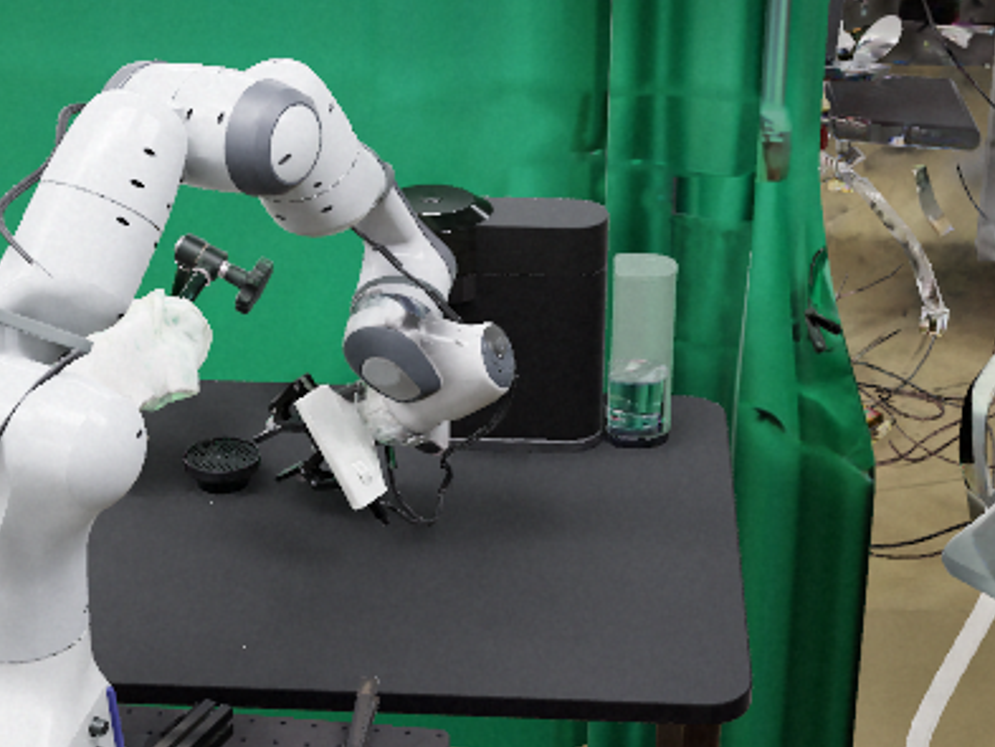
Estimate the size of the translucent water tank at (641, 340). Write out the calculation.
Physical size ~ 22.6 cm
Edge pixels: (637, 437), (646, 253)
Apparent size = sqrt((646 - 637)**2 + (437 - 253)**2) = 184 px
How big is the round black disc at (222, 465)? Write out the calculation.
Physical size ~ 8.7 cm
Edge pixels: (185, 465), (260, 465)
Apparent size = 260 - 185 = 75 px
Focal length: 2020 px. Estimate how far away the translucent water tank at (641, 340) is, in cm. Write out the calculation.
Depth = focal length * physical size / apparent size = 2020 * 22.6 / 184 = 248.1 cm
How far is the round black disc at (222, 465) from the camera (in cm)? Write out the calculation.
Depth = focal length * physical size / apparent size = 2020 * 8.7 / 75 = 234.3 cm
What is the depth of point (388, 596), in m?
2.150
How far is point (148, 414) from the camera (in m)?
2.539
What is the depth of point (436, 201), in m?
2.393
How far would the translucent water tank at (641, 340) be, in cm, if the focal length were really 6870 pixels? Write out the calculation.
Depth = focal length * physical size / apparent size = 6870 * 22.6 / 184 = 843.8 cm
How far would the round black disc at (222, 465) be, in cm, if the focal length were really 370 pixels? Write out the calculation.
Depth = focal length * physical size / apparent size = 370 * 8.7 / 75 = 42.9 cm
